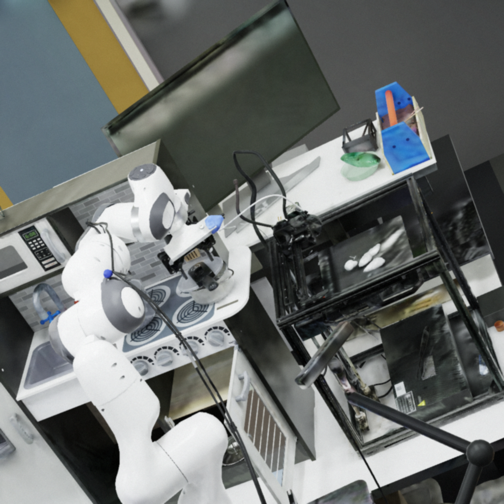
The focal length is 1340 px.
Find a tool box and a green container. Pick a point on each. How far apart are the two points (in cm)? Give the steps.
Tool box: at (401, 146), depth ≈ 343.8 cm
Green container: at (363, 168), depth ≈ 358.5 cm
Offset in the image plane ≈ 9.5 cm
Depth offset = 358.5 - 343.8 = 14.7 cm
Straight-line distance = √(offset in the image plane² + depth offset²) = √(9.5² + 14.7²) = 17.5 cm
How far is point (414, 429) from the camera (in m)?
2.610
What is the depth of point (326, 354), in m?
2.737
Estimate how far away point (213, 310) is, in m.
3.289
